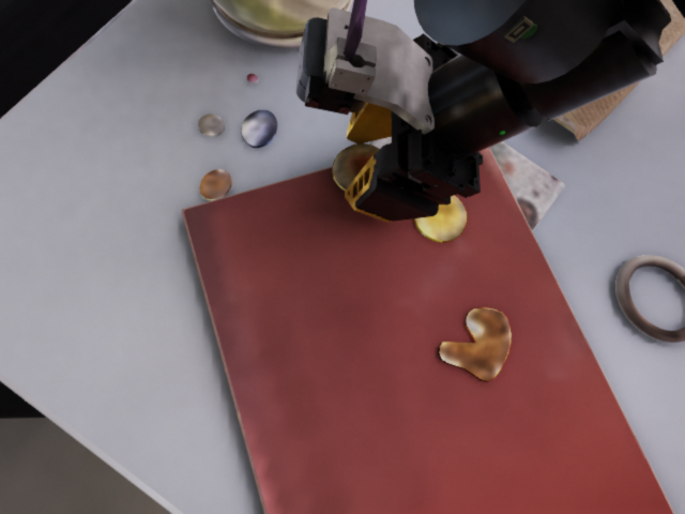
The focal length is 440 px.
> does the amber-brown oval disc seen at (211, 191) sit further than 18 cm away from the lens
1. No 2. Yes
2.
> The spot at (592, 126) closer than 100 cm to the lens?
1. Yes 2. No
1.
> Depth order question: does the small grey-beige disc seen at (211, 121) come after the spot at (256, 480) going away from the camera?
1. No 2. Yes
2.
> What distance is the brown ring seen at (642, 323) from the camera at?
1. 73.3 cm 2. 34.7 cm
2.
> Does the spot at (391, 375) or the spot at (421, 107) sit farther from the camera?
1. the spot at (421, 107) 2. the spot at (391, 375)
2.
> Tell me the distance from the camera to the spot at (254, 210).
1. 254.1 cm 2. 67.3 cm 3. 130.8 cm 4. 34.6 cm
4.
